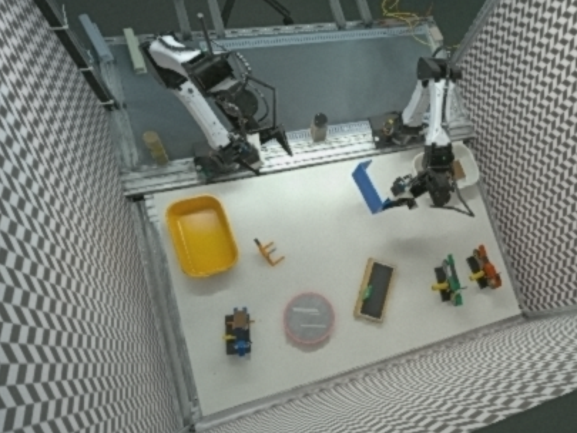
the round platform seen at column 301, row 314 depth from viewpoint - 136 cm
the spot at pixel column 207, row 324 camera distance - 137 cm
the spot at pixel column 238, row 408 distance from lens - 131 cm
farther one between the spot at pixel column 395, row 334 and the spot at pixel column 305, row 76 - the spot at pixel column 305, row 76
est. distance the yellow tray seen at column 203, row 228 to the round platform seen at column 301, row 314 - 41 cm
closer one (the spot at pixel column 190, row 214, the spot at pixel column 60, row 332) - the spot at pixel column 60, row 332
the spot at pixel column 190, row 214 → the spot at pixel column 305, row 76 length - 65 cm
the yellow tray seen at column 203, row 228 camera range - 146 cm
